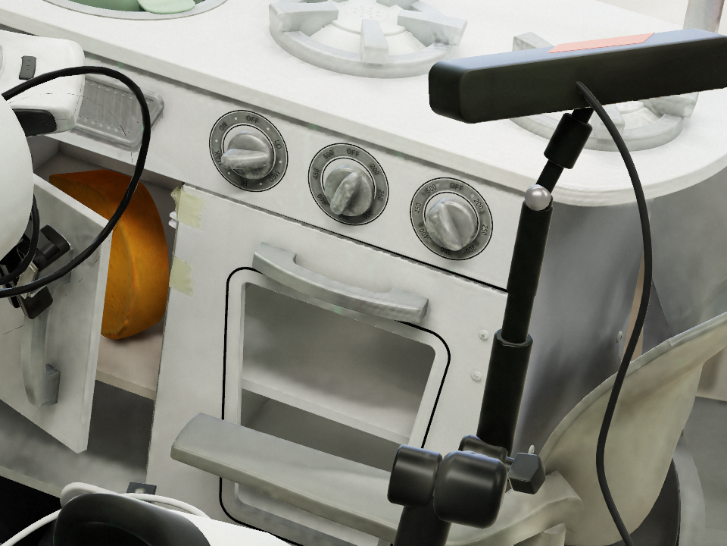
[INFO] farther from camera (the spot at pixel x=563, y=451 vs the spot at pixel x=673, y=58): spot at pixel x=563, y=451
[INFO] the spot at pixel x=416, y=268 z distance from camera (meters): 1.95
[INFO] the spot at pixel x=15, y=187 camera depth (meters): 1.26
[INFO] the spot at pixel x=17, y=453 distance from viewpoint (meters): 2.20
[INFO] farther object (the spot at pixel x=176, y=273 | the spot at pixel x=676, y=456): spot at pixel x=676, y=456
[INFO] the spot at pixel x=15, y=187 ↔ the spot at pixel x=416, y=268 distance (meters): 0.72
